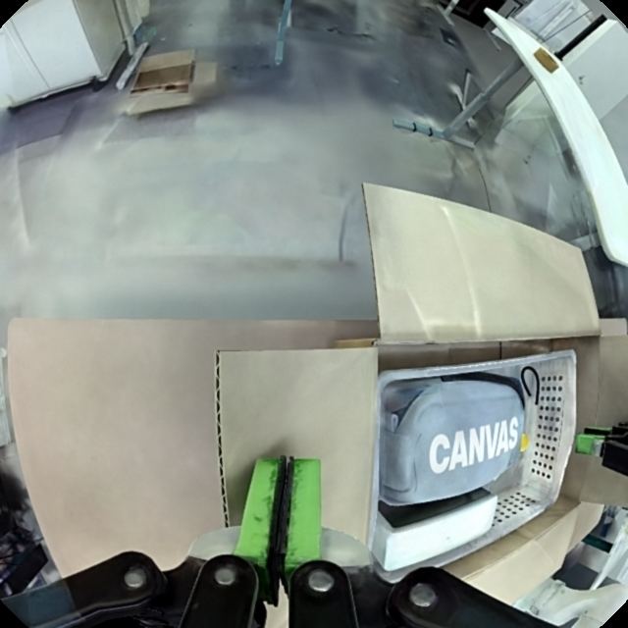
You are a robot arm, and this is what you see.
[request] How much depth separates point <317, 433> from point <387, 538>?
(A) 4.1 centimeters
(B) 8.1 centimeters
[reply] B
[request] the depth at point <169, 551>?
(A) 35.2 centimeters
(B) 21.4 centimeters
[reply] B
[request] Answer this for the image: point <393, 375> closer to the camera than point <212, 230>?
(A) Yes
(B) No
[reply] A
